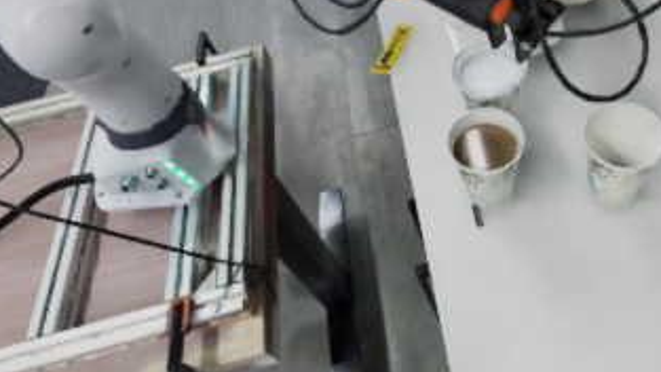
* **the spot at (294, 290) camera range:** 164.0 centimeters
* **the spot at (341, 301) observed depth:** 138.4 centimeters
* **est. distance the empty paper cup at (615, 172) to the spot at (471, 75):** 21.2 centimeters
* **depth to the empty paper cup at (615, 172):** 50.5 centimeters
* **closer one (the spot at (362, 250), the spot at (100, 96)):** The spot at (100, 96)
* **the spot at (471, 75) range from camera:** 62.1 centimeters
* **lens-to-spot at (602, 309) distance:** 54.3 centimeters
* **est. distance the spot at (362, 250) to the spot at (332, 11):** 110.7 centimeters
